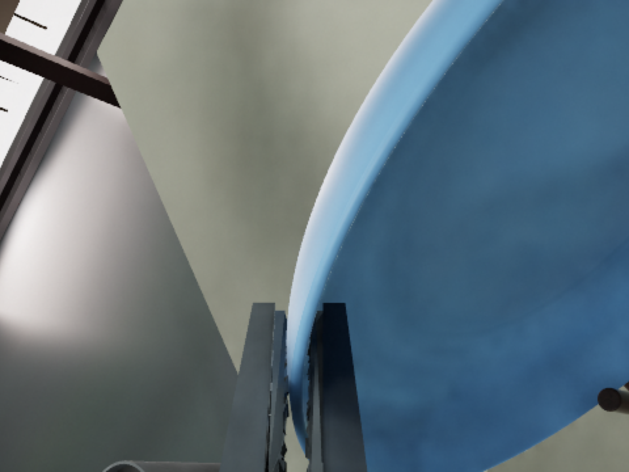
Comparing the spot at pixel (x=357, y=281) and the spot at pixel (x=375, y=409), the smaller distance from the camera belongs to the spot at pixel (x=357, y=281).
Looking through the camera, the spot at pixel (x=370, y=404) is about 18cm away.
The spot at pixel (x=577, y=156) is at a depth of 17cm.
